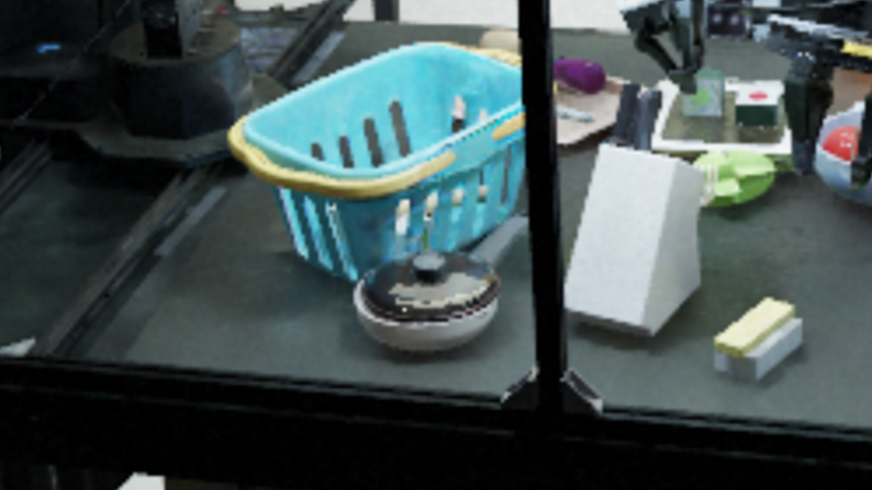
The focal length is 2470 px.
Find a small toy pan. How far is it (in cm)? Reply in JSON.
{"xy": [460, 285], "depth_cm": 199.1}
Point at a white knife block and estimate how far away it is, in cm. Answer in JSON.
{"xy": [646, 267], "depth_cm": 196.1}
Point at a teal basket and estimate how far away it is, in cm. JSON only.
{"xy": [436, 159], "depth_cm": 202.2}
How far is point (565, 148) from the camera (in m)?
2.310
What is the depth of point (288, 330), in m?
2.027
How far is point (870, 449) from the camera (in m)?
1.802
